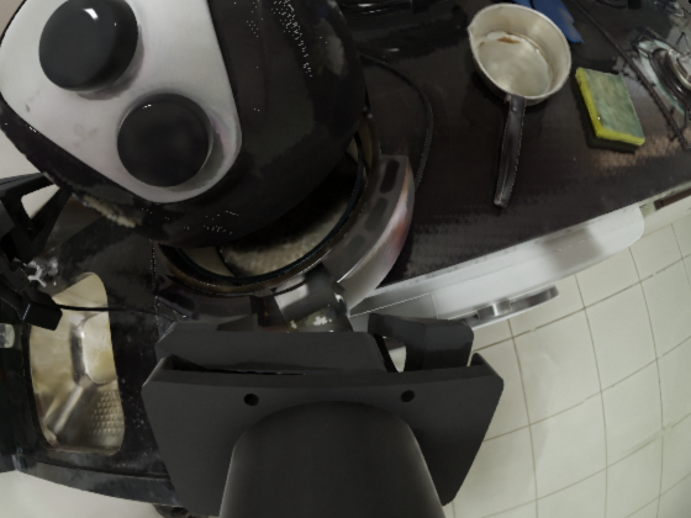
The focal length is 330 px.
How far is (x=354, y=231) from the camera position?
0.696 feet

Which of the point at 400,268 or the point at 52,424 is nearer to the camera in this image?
the point at 400,268

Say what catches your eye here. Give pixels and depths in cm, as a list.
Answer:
- metal saucepan [526,52]: 32.8 cm

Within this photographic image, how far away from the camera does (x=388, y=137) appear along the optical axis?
366 mm

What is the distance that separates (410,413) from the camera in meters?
0.08

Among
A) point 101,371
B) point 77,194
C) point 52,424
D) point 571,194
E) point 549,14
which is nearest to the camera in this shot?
point 77,194

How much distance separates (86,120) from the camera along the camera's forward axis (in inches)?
4.29

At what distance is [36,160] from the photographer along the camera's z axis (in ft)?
0.38

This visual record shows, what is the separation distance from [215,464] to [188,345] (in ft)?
0.12

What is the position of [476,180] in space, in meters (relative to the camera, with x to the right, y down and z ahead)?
(0.145, -0.085, 0.335)

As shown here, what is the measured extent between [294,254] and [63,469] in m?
0.60

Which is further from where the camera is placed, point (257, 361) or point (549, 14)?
point (549, 14)

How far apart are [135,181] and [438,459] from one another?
0.18 metres

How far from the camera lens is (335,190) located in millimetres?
336

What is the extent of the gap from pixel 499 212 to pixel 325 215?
18.4cm

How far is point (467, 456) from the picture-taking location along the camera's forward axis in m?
0.09

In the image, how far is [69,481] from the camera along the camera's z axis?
1.126ft

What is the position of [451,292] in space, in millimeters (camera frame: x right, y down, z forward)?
(137, 42, 411)
